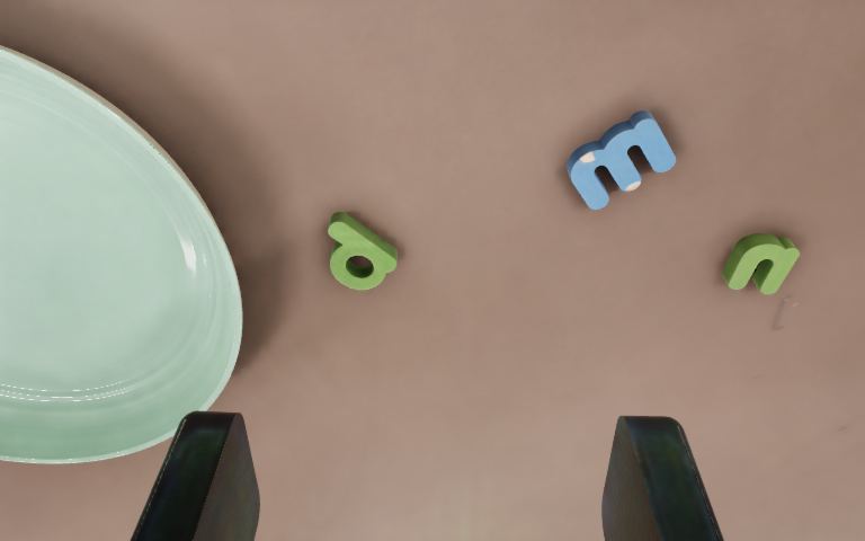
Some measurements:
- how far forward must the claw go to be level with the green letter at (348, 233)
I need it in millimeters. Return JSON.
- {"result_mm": 164}
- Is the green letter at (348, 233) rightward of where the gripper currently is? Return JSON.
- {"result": false}
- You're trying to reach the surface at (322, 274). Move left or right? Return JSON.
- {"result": "left"}
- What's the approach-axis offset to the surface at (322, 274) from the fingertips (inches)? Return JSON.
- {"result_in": 6.8}
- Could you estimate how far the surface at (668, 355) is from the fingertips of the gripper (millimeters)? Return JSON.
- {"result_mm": 251}
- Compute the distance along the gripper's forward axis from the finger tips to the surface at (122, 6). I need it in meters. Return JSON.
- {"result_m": 0.172}
